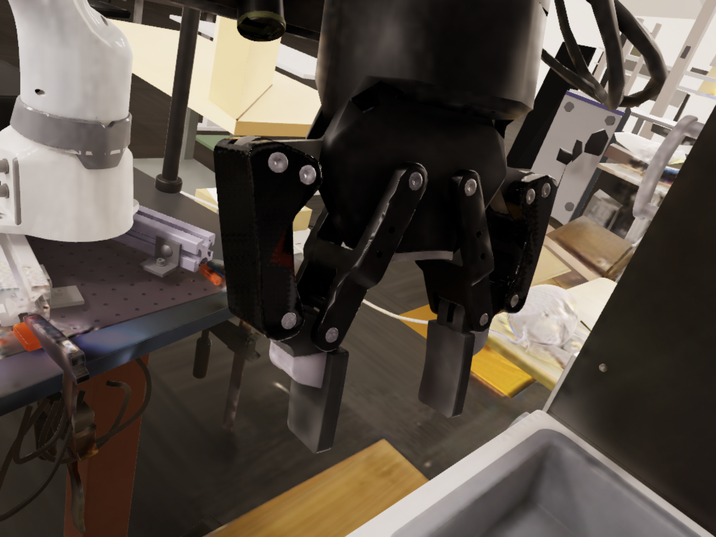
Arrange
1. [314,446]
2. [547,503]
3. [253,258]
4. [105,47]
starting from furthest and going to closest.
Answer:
[105,47] > [547,503] > [314,446] > [253,258]

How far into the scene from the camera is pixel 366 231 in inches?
6.98

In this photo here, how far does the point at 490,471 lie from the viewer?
46.7 centimetres

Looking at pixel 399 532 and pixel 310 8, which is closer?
pixel 310 8

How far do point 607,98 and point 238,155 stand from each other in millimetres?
110

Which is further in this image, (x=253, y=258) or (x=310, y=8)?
(x=310, y=8)

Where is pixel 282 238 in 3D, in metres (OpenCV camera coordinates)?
(-0.022, -0.009, 0.159)

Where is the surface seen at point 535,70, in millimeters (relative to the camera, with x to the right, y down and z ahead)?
(58, -64, 180)

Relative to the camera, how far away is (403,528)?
15.41 inches

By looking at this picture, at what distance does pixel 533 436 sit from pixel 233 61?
57.08 inches

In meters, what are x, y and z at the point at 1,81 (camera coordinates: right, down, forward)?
(-0.665, -0.349, 1.037)

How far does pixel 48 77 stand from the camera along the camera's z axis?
571 mm

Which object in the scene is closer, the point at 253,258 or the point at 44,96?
the point at 253,258

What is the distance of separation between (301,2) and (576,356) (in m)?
0.449

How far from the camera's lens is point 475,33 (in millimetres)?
158

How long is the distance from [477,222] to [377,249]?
0.149 ft

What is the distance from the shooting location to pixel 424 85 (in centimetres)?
16.0

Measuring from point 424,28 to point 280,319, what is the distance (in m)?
0.093

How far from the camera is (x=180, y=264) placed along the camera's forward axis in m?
0.749

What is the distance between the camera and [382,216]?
0.175 meters

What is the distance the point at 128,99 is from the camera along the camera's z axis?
640 millimetres

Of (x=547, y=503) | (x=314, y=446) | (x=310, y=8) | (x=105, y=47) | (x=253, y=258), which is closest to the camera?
(x=253, y=258)

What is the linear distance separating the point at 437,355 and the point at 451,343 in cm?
1.1
